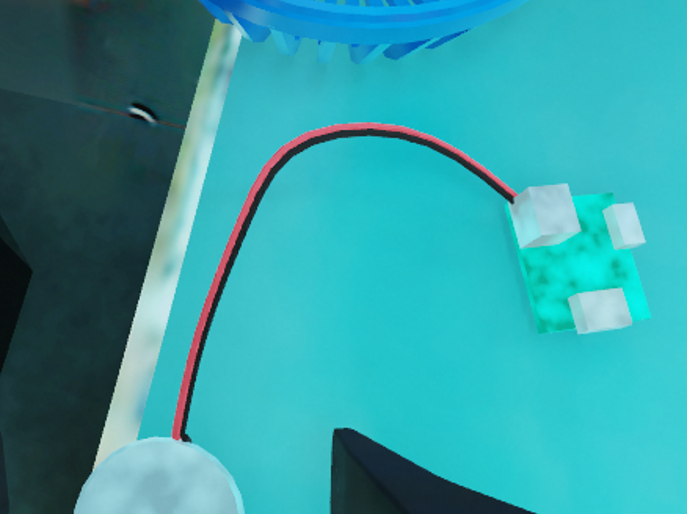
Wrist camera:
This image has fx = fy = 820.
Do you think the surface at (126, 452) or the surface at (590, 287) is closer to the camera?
the surface at (126, 452)

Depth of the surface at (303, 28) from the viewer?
about 11.7 cm

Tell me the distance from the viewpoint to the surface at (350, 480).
about 9.3 cm

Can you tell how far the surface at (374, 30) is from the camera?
about 11.6 cm

